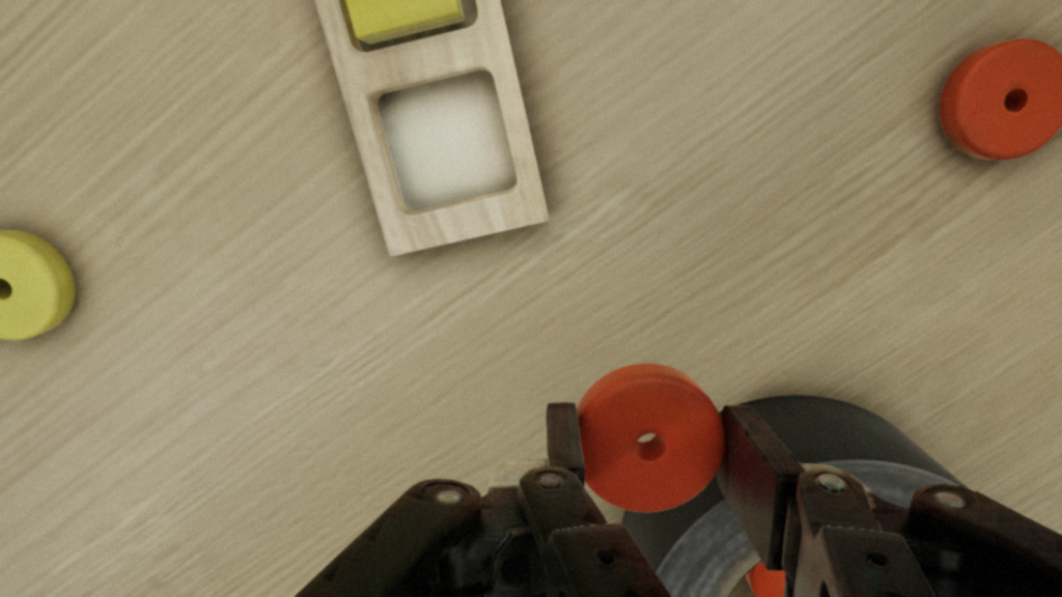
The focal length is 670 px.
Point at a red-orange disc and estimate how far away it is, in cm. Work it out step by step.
Pixel: (663, 468)
Opposite edges: (643, 362), (661, 510)
Apparent size = sqrt((661 - 643)^2 + (510 - 362)^2) = 149 px
Actual size ≈ 3.8 cm
Depth = focal length * actual size / apparent size = 670 * 3.8 / 149 = 17.1 cm
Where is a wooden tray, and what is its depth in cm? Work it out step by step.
Pixel: (432, 84)
Opposite edges: (352, 128), (520, 90)
Apparent size = sqrt((520 - 352)^2 + (128 - 90)^2) = 172 px
Actual size ≈ 5.3 cm
Depth = focal length * actual size / apparent size = 670 * 5.3 / 172 = 20.6 cm
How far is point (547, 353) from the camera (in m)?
0.244
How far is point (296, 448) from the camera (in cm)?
25.3
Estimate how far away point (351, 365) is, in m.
0.245
